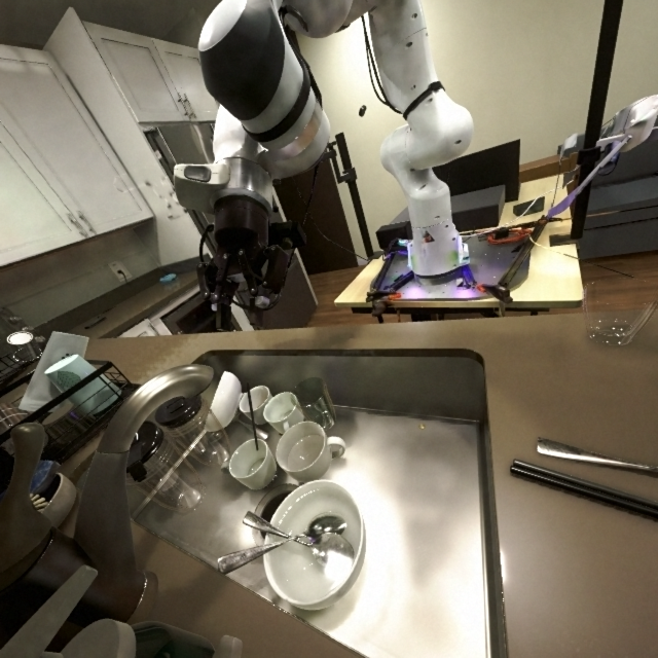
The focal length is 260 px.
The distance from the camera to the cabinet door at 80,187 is 61 inches.
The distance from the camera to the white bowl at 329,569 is 15 inches.
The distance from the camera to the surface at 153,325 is 63 inches.
